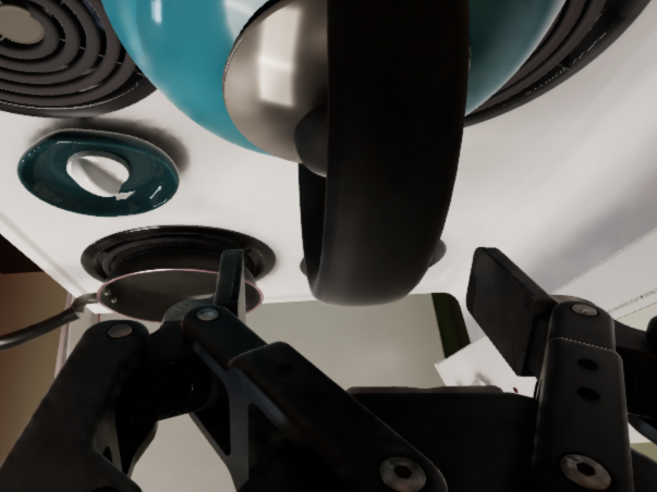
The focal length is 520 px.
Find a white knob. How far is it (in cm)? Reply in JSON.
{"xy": [95, 174], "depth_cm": 42.2}
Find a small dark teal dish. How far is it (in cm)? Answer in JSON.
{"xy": [60, 191], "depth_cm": 46.3}
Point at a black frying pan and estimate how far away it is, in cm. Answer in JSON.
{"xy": [170, 269], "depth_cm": 56.3}
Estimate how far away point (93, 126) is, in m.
0.397
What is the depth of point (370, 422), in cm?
7.7
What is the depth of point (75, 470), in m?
0.074
